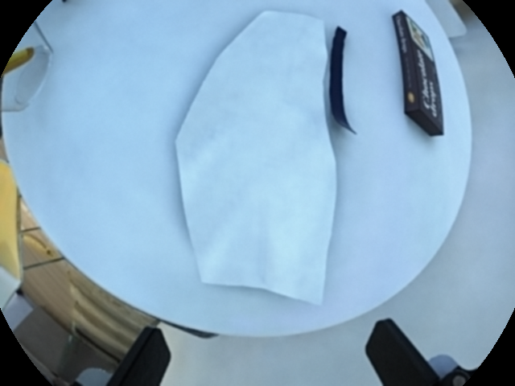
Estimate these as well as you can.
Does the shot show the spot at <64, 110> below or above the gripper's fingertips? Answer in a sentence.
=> In the shot, the spot at <64, 110> is above the gripper's fingertips.
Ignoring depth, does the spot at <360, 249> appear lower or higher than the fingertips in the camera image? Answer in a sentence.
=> In the camera image, the spot at <360, 249> appears higher than the fingertips.
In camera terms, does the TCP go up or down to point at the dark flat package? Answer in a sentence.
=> For pointing at the dark flat package, the required shift in the wrist image is up.
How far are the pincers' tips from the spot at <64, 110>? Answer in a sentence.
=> The spot at <64, 110> is located 6.7 in from the end effector's fingertips.
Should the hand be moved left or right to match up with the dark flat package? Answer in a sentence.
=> Aligning the TCP with the dark flat package requires a shift to the right.
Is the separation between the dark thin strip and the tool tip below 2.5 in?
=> no
